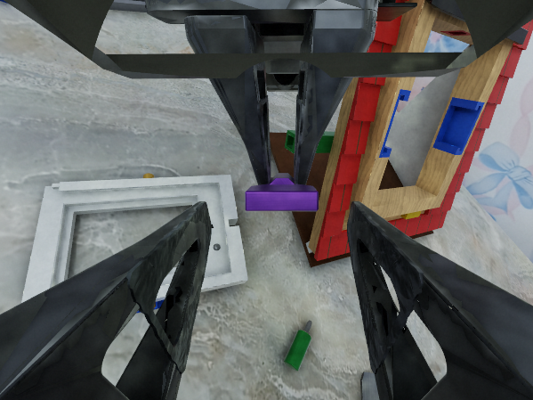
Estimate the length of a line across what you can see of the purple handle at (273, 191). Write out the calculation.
Actual span: about 2.7 cm
Endpoints: (245, 191), (318, 191)
Apparent span = 318 - 245 = 73 px
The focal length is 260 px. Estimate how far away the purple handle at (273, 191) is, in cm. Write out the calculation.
Distance = focal length * actual span / apparent span = 260 * 2.7 / 73 = 9.6 cm
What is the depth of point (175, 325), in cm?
7.9
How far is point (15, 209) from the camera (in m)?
0.216
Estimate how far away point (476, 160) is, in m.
0.524
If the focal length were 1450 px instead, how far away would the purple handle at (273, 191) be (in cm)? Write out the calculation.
Distance = focal length * actual span / apparent span = 1450 * 2.7 / 73 = 53.6 cm
